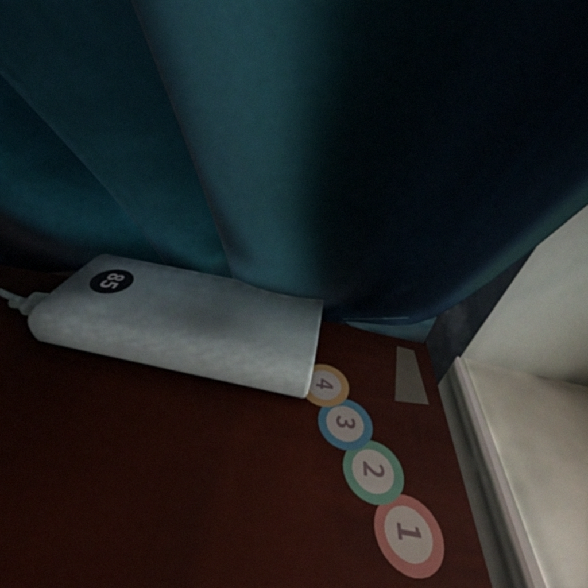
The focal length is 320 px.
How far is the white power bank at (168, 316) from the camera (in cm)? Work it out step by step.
Real size ≈ 14.8 cm
Edges: (52, 291), (316, 349)
Size in the image = √((316 - 52)² + (349 - 291)²) = 270 px
Depth = focal length · real size / size in the image = 320 · 14.8 / 270 = 17.5 cm
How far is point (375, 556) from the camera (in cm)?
12.3
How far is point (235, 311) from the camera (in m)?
0.184
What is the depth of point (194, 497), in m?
0.132
